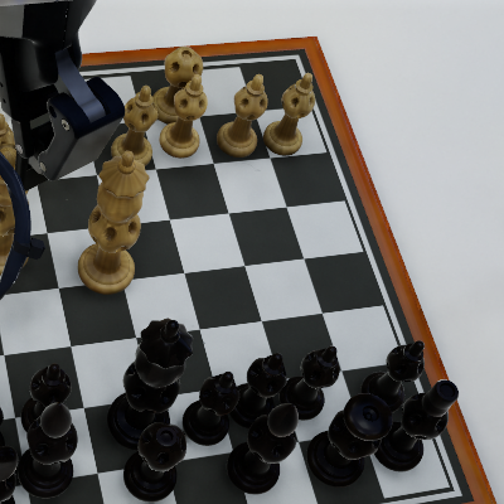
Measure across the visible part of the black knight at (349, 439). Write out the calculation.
Physical span ≈ 2.6 cm
Edges: (331, 422), (367, 456)
Span in the image = √((367 − 331)² + (456 − 422)²) = 50 px
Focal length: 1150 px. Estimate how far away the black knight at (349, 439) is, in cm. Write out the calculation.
Depth = focal length × physical span / span in the image = 1150 × 2.6 / 50 = 59.8 cm
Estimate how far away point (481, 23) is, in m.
0.881
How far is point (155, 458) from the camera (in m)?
0.590
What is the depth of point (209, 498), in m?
0.639
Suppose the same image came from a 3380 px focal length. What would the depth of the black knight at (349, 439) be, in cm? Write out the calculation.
Depth = focal length × physical span / span in the image = 3380 × 2.6 / 50 = 175.8 cm
